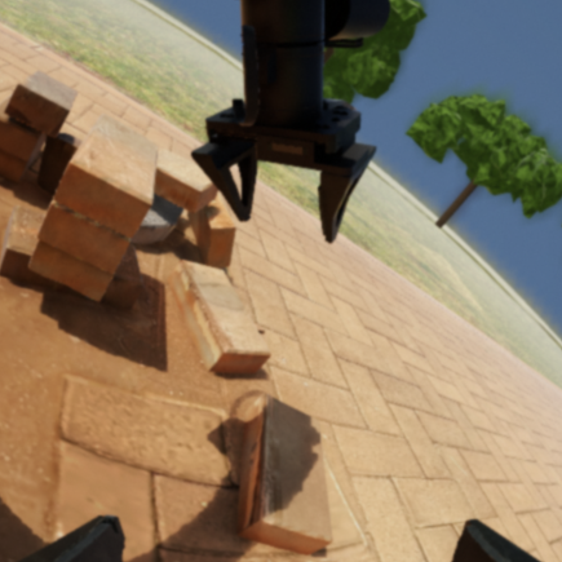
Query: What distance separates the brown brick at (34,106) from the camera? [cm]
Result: That's 50.8 cm.
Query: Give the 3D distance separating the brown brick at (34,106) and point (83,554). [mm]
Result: Looks like 636 mm.
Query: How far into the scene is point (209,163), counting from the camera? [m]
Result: Point (209,163) sits about 0.304 m away.
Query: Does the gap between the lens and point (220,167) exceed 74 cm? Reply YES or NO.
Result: NO
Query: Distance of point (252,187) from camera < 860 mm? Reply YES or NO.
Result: YES
